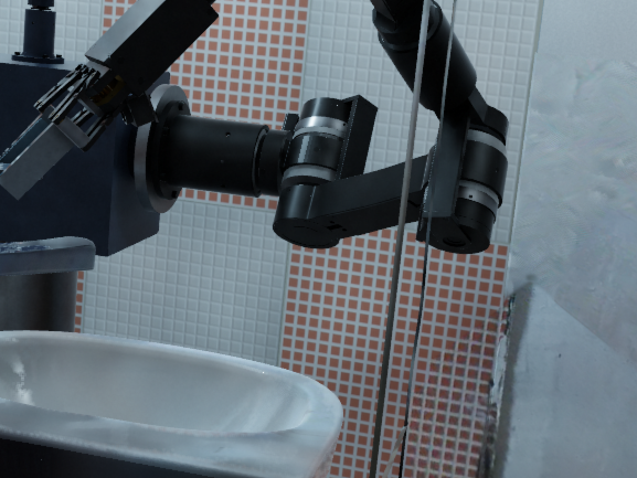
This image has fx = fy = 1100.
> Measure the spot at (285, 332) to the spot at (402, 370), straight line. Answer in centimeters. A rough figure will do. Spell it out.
Twenty-one centimetres.
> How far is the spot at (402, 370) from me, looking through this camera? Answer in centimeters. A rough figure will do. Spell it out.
One hundred eighty-nine centimetres.
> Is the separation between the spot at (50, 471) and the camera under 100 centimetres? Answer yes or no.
Yes.
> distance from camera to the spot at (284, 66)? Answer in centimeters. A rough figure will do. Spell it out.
One hundred eighty-four centimetres.
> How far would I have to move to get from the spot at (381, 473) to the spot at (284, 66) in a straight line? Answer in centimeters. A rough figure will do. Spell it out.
Seventy-two centimetres.
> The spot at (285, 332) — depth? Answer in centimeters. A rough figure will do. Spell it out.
One hundred ninety-two centimetres.
